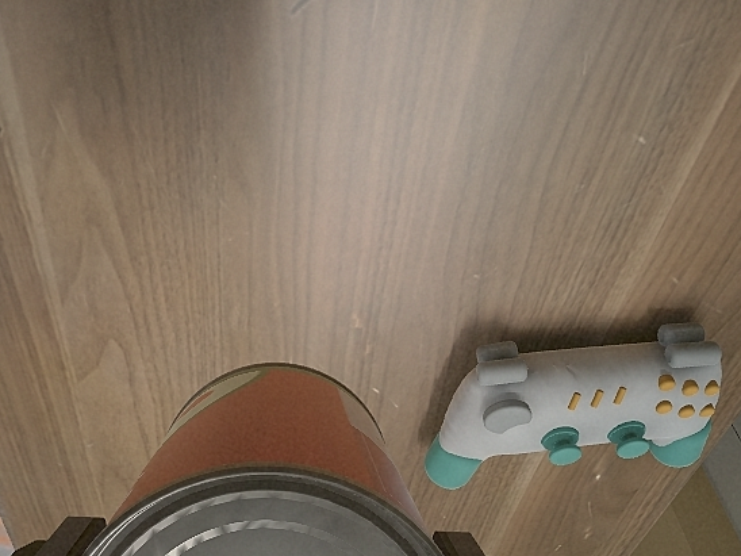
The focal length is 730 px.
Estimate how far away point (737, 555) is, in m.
1.61
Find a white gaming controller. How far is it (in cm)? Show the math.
Position in the image: (563, 403)
Edge pixels: (445, 417), (719, 390)
Size in pixels = sqrt((719 - 445)**2 + (417 - 390)**2) = 275 px
True size ~ 13.5 cm
Distance = focal length * true size / size in pixels = 730 * 13.5 / 275 = 35.8 cm
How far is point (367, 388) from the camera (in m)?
0.41
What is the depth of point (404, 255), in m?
0.34
